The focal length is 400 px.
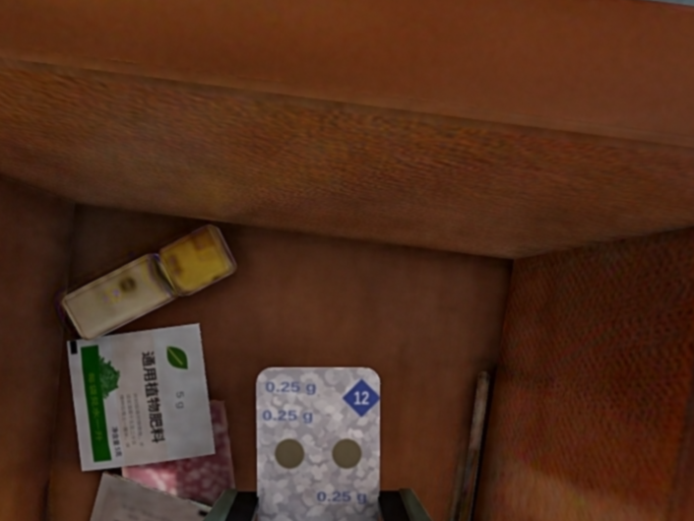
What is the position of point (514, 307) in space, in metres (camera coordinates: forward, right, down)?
(0.183, 0.075, 0.025)

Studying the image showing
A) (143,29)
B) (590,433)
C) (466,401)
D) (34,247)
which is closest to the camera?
(143,29)

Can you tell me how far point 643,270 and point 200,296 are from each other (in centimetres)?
16.7

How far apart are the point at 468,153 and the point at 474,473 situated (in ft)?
0.527

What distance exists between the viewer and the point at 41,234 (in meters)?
0.163

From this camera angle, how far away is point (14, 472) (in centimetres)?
14.8

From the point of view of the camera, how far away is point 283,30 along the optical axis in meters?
0.062

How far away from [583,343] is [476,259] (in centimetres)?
6.8

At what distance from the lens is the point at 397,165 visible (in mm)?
84

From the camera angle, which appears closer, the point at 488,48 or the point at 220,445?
the point at 488,48

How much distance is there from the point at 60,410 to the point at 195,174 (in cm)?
15.1

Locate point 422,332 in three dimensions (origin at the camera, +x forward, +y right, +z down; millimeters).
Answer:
(187, 35, 37)

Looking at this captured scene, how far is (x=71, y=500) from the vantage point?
0.555 feet

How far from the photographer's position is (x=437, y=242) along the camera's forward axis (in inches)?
6.78

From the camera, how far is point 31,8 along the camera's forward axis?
6.0cm

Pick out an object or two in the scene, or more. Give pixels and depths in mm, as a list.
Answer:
- small pink sachet [204,474]: 171 mm
- blister pack [335,418]: 118 mm

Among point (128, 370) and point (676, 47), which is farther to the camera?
point (128, 370)

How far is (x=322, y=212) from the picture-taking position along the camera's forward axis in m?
0.138
